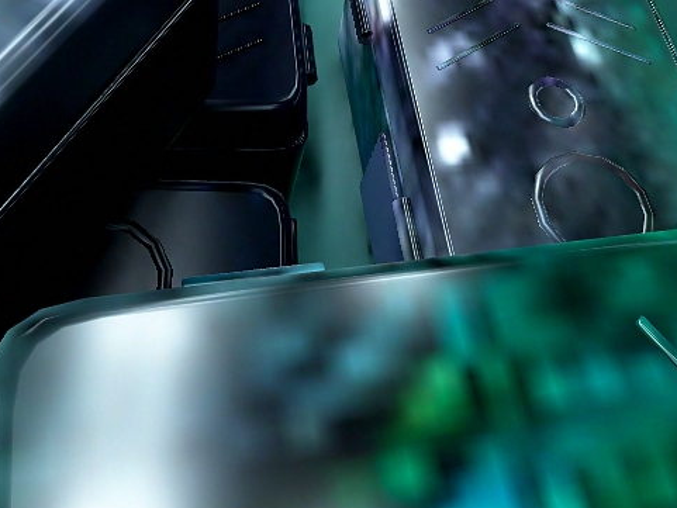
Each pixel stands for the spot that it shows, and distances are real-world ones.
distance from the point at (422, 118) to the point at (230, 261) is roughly two inches
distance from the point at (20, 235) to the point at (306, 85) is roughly three inches
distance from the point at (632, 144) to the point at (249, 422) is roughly five inches
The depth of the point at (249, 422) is two inches.
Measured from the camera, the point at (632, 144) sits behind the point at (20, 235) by three inches.
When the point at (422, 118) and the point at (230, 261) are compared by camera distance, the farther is the point at (422, 118).
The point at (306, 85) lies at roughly five inches from the camera.
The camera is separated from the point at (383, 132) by six inches.
